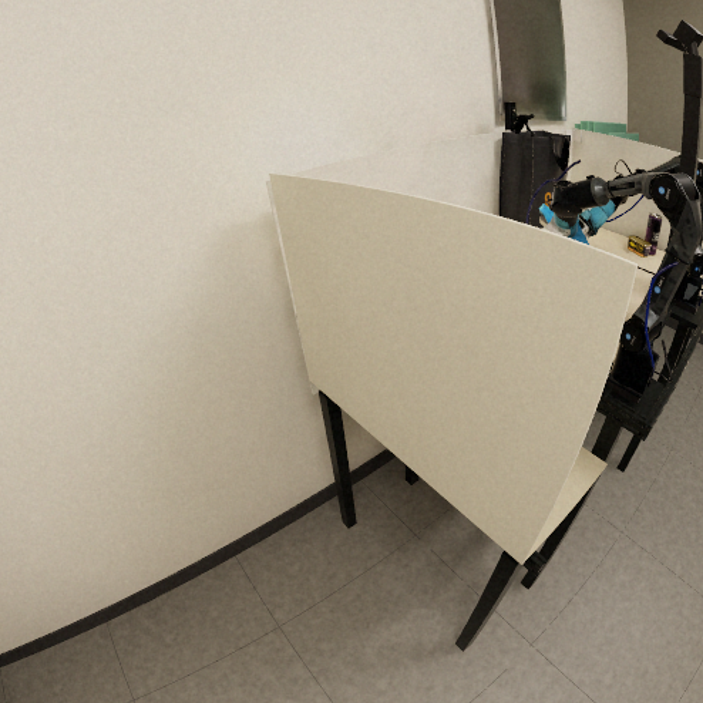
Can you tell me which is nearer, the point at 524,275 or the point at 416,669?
the point at 524,275

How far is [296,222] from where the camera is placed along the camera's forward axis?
79.6cm

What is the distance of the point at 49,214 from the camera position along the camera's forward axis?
0.639 meters

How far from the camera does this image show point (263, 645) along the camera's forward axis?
1104 mm

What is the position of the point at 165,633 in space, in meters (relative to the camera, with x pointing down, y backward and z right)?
(1.001, -1.120, -0.641)

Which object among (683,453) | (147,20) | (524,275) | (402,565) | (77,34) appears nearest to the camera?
(524,275)

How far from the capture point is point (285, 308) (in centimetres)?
110.2

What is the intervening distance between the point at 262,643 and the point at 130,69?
1.630 meters

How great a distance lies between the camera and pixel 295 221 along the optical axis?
2.619ft

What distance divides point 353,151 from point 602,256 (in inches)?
33.18

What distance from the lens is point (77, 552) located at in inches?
38.12

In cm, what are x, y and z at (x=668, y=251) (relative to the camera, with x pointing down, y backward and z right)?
(-18.1, -56.5, 55.4)

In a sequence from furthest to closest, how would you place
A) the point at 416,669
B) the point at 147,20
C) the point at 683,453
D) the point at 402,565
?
1. the point at 683,453
2. the point at 402,565
3. the point at 416,669
4. the point at 147,20

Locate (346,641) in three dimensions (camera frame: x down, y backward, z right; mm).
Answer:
(932, -1112, 4)

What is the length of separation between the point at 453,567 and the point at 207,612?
89.7 cm

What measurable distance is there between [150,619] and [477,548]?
124.1 centimetres

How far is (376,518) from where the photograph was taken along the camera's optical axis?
1509 millimetres

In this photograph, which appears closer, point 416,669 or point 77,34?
point 77,34

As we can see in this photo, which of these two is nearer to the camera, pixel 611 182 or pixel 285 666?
pixel 611 182

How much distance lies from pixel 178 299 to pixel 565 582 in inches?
60.02

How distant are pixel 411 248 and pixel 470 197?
2.562 ft

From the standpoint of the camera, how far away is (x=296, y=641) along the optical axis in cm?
111.8

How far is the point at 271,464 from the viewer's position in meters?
1.321
